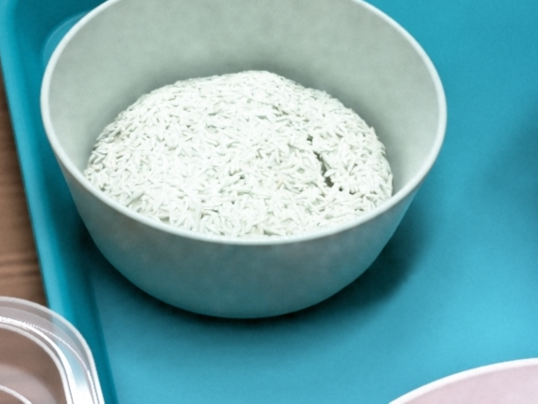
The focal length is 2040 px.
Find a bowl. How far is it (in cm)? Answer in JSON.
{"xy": [373, 82], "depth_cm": 63.2}
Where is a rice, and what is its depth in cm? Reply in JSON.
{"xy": [232, 140], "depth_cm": 60.7}
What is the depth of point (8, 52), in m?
0.650
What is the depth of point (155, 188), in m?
0.597
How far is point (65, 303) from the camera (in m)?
0.575
